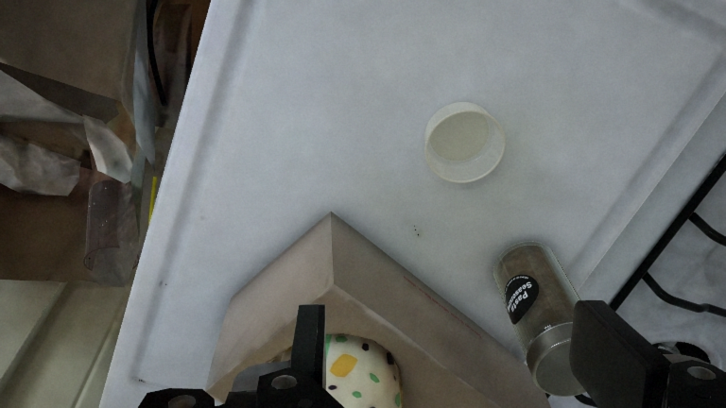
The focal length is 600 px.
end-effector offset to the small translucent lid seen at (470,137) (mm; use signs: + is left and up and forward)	-50, 26, 193
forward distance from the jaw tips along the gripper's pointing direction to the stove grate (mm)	248
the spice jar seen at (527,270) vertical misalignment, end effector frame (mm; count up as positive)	-55
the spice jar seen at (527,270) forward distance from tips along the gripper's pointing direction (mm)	183
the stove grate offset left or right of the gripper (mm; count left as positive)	-234
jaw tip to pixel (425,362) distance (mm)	179
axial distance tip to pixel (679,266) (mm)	298
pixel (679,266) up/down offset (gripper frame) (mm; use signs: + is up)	-99
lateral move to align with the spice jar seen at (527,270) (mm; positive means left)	-87
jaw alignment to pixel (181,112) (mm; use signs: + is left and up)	116, 41
